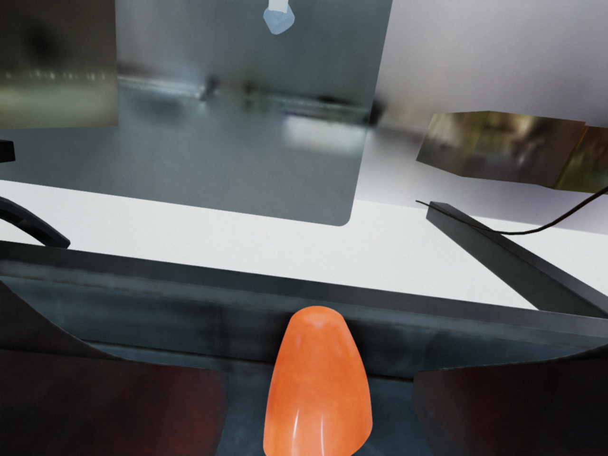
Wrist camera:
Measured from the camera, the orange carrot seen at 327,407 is 85 millimeters away.
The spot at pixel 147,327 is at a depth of 111 millimeters.
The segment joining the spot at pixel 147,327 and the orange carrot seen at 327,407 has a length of 65 millimeters.
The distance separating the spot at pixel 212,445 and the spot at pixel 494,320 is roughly 105 millimeters.
